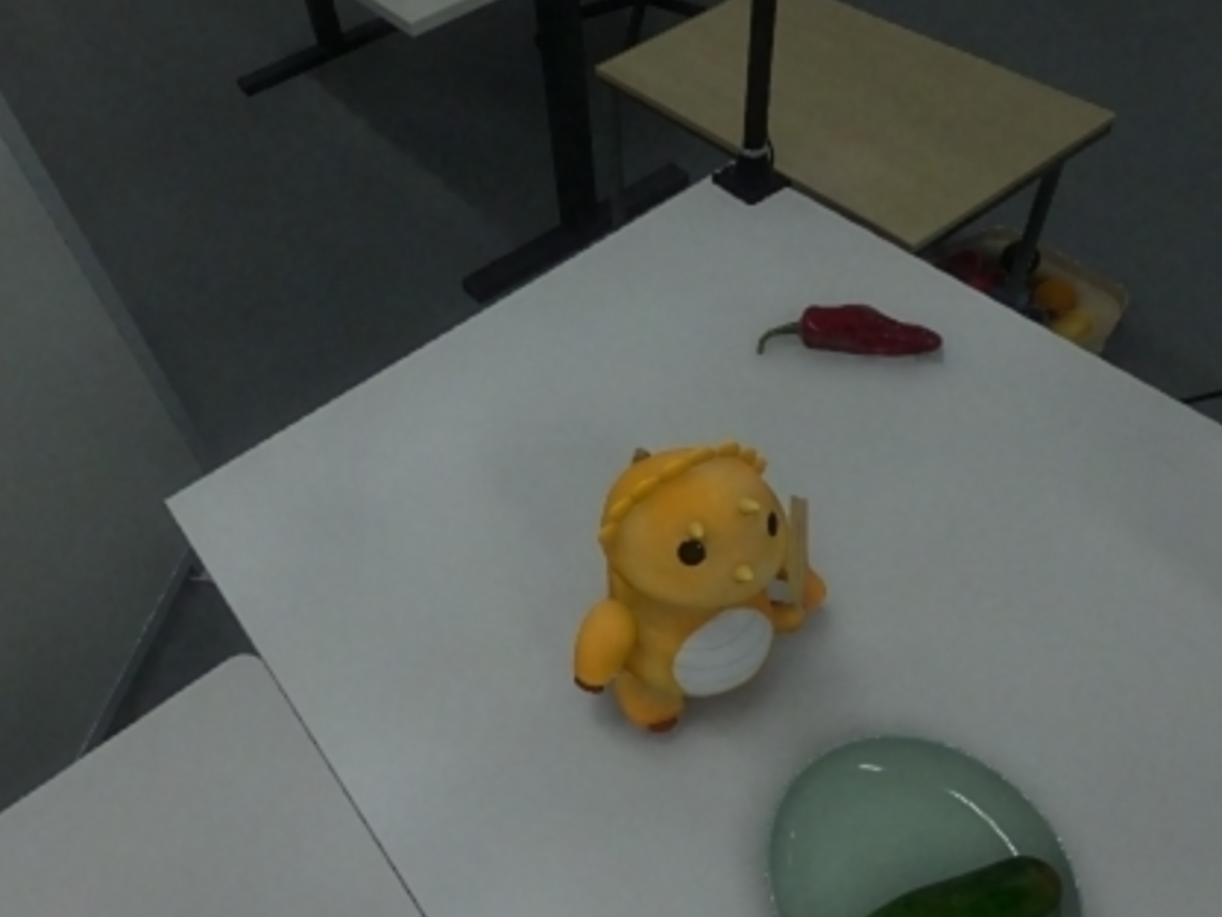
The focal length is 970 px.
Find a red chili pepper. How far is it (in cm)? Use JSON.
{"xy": [857, 329], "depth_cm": 97.5}
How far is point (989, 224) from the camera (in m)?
2.230
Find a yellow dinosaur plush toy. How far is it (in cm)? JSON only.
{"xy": [669, 581], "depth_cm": 63.4}
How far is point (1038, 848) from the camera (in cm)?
65.9
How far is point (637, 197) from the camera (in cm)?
239.4
